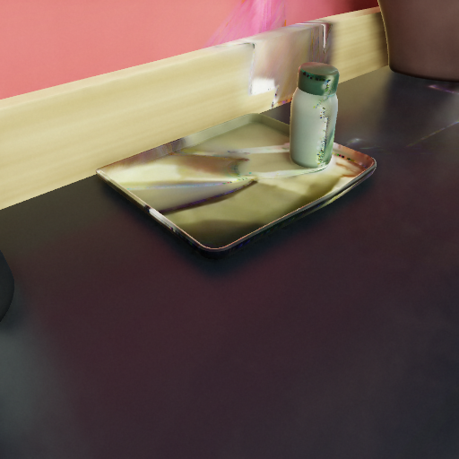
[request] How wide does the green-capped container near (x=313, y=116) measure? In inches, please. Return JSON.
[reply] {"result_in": 1.5}
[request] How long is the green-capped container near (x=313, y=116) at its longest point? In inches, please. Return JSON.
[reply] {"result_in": 2.5}
